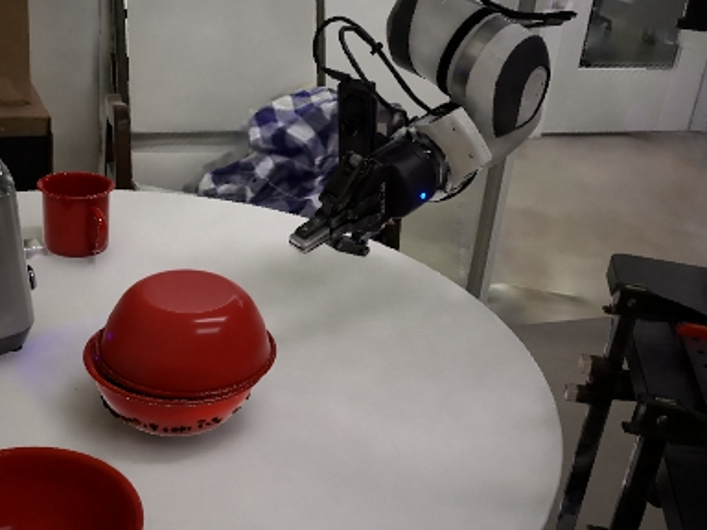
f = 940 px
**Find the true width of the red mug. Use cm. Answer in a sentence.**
The real width of the red mug is roughly 8.1 cm.

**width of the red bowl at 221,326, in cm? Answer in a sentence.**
Edge to edge, the red bowl at 221,326 spans about 15.9 cm.

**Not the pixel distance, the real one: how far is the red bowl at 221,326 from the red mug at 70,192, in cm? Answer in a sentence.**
The Euclidean distance from the red bowl at 221,326 to the red mug at 70,192 measures 47.2 cm.

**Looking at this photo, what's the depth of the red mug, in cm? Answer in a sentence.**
The distance from the camera to the red mug is 118.8 cm.

